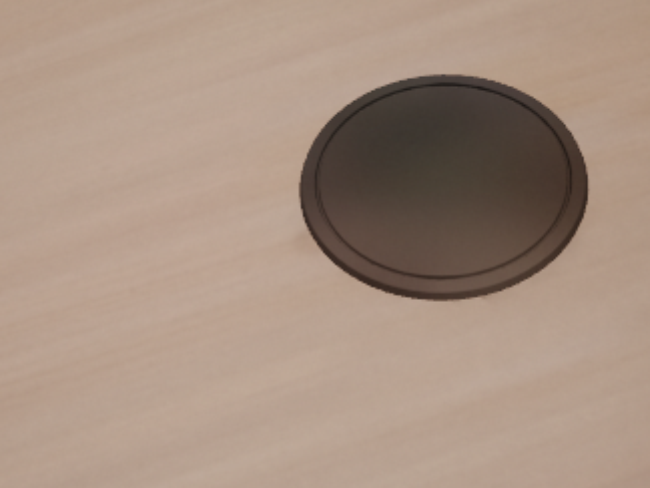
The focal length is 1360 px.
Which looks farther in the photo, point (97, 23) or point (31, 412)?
point (97, 23)

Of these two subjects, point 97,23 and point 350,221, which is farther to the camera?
point 97,23

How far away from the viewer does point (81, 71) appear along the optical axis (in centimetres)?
26.2

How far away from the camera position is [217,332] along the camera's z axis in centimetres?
22.3

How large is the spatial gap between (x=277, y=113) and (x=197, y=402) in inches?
2.44

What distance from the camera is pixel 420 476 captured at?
204 millimetres

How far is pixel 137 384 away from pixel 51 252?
1.30 inches

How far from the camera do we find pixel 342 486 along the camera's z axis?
0.204 meters

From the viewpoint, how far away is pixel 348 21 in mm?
264

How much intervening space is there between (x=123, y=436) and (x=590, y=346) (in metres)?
0.075

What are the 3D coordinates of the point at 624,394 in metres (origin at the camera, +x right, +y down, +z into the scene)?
(0.046, 0.023, 0.209)

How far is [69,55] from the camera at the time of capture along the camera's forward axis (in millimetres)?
265

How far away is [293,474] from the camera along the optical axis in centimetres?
20.6

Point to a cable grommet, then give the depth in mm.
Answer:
[404, 171], 237 mm

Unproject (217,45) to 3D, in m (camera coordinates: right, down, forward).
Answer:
(-0.021, -0.039, 0.263)

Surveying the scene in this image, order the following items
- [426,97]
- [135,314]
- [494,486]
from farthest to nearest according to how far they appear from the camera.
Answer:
[426,97] > [135,314] > [494,486]

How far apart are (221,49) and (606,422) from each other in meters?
0.106

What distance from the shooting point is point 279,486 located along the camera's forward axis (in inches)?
8.07
